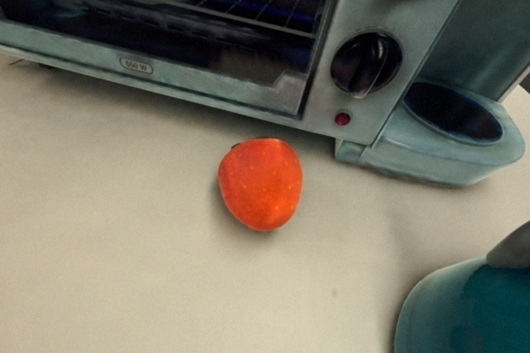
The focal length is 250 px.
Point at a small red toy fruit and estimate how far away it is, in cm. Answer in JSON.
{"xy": [265, 205], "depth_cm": 12.4}
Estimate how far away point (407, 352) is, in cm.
11.2
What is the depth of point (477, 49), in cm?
23.5
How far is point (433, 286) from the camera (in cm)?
12.7
